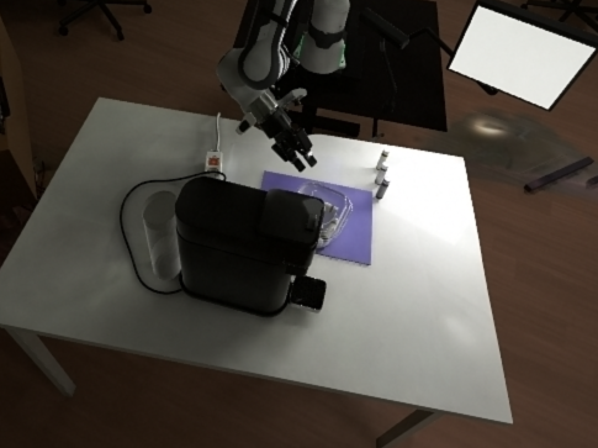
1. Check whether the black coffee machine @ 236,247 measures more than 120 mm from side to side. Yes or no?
yes
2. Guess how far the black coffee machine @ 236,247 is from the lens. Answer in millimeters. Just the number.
871
